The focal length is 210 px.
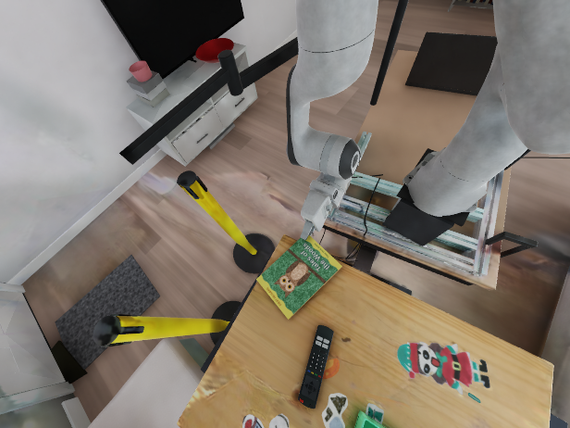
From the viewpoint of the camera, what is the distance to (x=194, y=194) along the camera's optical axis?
0.74 m

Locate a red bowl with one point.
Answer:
(216, 60)

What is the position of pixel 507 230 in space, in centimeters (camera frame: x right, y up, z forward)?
(146.4, -11.0, 154.9)

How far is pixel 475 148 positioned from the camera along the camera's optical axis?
44.1 centimetres

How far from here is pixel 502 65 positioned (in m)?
0.32

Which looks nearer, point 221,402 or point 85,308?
point 221,402

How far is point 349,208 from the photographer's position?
872mm

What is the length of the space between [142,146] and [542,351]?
6.618 feet

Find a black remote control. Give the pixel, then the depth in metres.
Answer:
(317, 359), 0.474 metres

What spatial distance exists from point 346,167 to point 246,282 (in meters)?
1.25

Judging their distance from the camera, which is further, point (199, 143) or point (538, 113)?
point (199, 143)

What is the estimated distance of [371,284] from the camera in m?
0.55

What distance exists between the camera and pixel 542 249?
147.8 centimetres

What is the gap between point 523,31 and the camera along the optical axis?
27.7 cm

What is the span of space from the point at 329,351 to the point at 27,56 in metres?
2.14

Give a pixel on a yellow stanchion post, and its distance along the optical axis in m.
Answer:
(108,336), 0.486 m

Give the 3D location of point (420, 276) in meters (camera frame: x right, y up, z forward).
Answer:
(0.861, -0.406, 1.455)

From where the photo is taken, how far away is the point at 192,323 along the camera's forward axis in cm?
83.9

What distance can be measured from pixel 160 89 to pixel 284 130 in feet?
3.69

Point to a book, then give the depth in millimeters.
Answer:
(305, 273), 561 millimeters

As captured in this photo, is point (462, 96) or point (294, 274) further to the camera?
point (462, 96)
